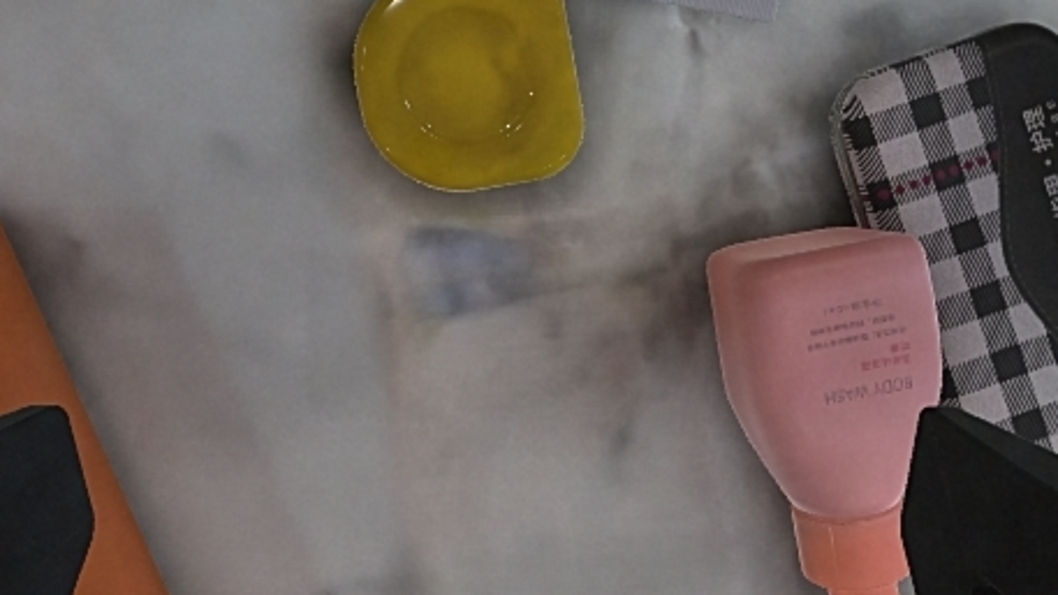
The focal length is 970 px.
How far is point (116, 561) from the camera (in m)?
0.200
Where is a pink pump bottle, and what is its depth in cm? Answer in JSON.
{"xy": [853, 387], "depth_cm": 19.7}
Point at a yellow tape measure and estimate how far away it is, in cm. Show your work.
Pixel: (468, 93)
Edge pixels: (357, 89), (571, 53)
Apparent span = sqrt((571 - 357)^2 + (89 - 53)^2) = 217 px
Actual span: about 4.6 cm
Depth = focal length * actual span / apparent span = 970 * 4.6 / 217 = 20.6 cm
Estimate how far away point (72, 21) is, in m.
0.216
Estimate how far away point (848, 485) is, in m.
0.202
